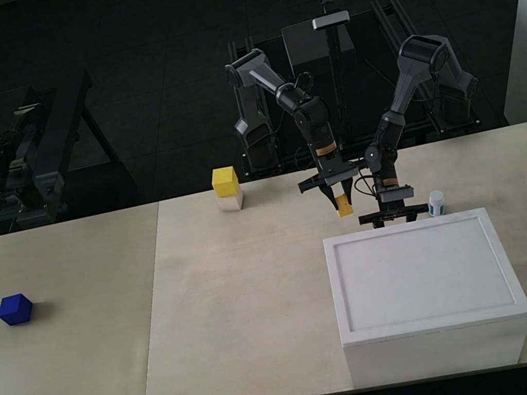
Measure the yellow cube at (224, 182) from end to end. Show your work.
Actual size ≈ 8.2 cm
Edge pixels: (222, 168), (227, 195)
Size in pixels = √((227 - 222)² + (195 - 168)²) = 27 px
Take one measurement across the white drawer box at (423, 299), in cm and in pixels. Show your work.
Actual size ≈ 34.7 cm
Edge pixels: (336, 315), (519, 282)
Size in pixels = √((519 - 336)² + (315 - 282)²) = 186 px
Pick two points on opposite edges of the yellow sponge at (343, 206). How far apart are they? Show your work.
Actual size ≈ 5.3 cm
Edge pixels: (339, 194), (346, 215)
Size in pixels = √((346 - 339)² + (215 - 194)²) = 22 px
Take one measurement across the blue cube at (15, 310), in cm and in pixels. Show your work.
Actual size ≈ 8.3 cm
Edge pixels: (12, 295), (19, 323)
Size in pixels = √((19 - 12)² + (323 - 295)²) = 29 px
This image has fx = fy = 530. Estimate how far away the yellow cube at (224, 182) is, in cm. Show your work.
Depth = focal length · actual size / size in pixels = 530 · 8.2 / 27 = 161.0 cm
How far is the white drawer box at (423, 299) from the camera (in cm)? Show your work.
Depth = focal length · actual size / size in pixels = 530 · 34.7 / 186 = 98.9 cm
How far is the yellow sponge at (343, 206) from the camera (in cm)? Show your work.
Depth = focal length · actual size / size in pixels = 530 · 5.3 / 22 = 127.7 cm
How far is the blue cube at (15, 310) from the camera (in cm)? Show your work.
Depth = focal length · actual size / size in pixels = 530 · 8.3 / 29 = 151.7 cm
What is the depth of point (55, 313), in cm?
149.4
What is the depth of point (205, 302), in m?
1.401
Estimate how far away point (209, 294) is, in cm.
141.4
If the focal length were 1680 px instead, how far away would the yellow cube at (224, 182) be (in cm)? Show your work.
Depth = focal length · actual size / size in pixels = 1680 · 8.2 / 27 = 510.2 cm
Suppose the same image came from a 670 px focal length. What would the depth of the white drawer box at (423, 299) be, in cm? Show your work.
Depth = focal length · actual size / size in pixels = 670 · 34.7 / 186 = 125.0 cm
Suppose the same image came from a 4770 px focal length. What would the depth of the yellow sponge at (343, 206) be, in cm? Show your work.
Depth = focal length · actual size / size in pixels = 4770 · 5.3 / 22 = 1149.1 cm
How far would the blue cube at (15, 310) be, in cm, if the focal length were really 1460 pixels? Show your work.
Depth = focal length · actual size / size in pixels = 1460 · 8.3 / 29 = 417.9 cm
